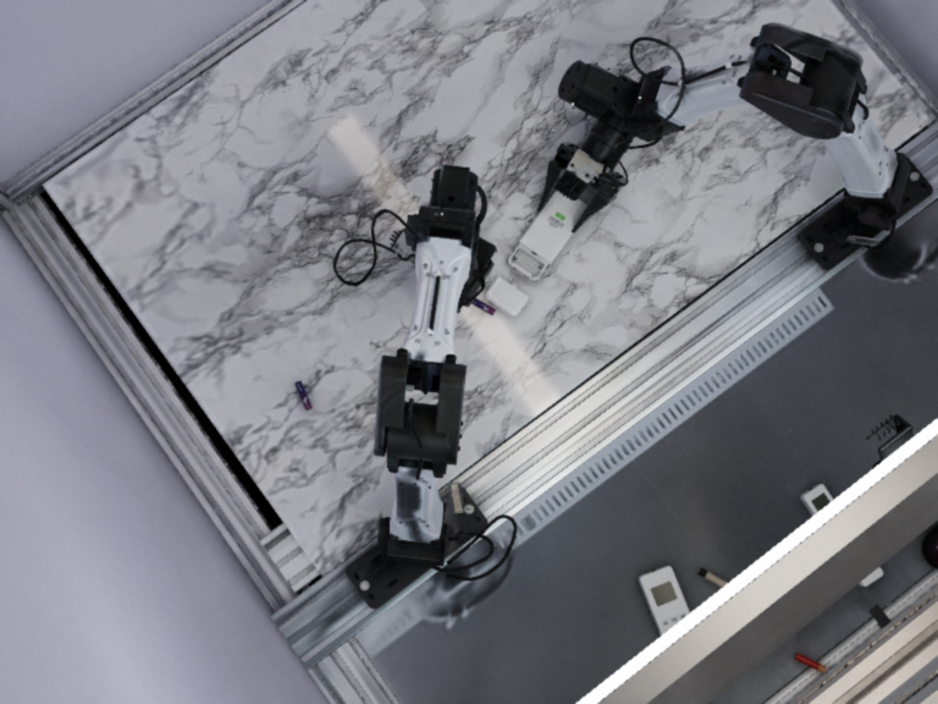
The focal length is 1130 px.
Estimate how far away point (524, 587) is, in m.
1.563
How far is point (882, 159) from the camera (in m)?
1.429
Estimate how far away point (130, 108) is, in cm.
168.5
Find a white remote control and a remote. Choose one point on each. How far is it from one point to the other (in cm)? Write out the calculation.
White remote control: at (557, 210), depth ≈ 162.3 cm
Remote: at (662, 582), depth ≈ 154.6 cm
Difference across the image ≈ 53.6 cm
Depth difference = 162.3 - 154.6 = 7.7 cm
Distance = √(difference across the image² + depth difference²) = √(53.6² + 7.7²) = 54.2 cm
